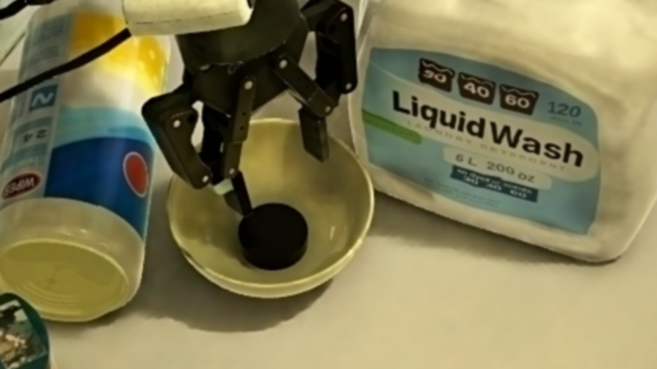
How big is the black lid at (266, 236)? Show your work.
True size ≈ 4.8 cm
Edge pixels: (238, 236), (307, 236)
Size in pixels = 307 − 238 = 69 px
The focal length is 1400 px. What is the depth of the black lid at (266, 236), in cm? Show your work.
Depth = focal length × true size / size in pixels = 1400 × 4.8 / 69 = 97.4 cm
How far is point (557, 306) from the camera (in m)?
0.949
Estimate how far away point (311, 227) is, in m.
0.997
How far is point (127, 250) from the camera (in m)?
0.913
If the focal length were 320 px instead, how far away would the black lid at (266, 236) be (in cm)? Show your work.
Depth = focal length × true size / size in pixels = 320 × 4.8 / 69 = 22.3 cm
